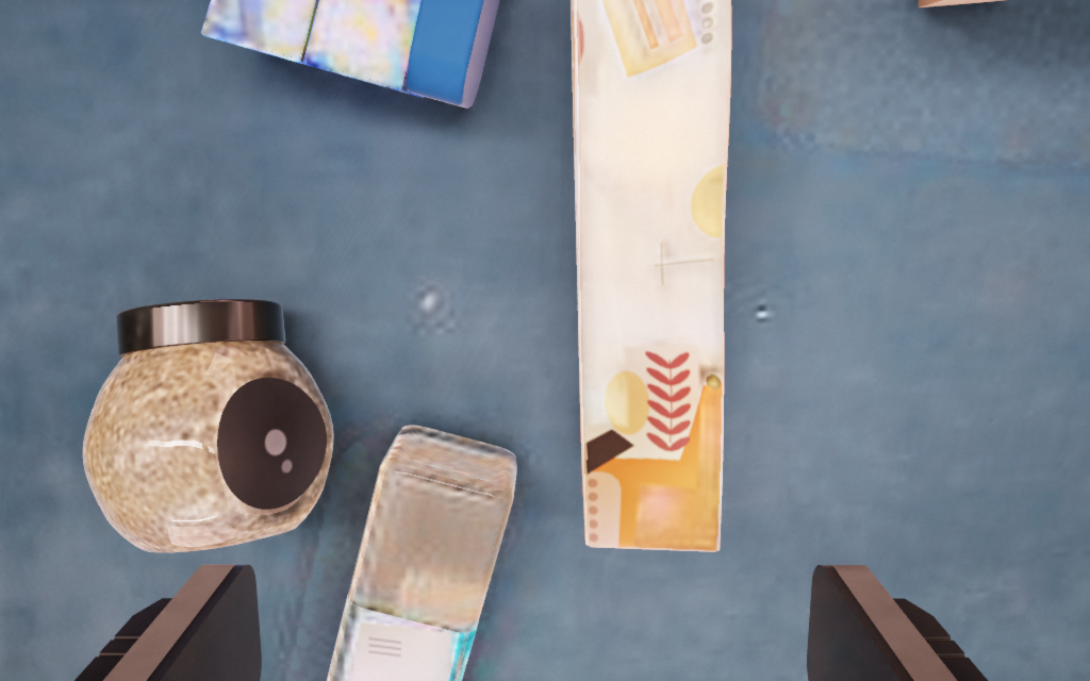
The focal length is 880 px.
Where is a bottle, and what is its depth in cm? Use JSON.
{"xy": [413, 540], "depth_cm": 36.5}
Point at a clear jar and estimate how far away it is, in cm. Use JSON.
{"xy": [176, 418], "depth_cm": 31.9}
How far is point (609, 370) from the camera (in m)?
0.32
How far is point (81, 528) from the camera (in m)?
0.43
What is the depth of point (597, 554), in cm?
42.5
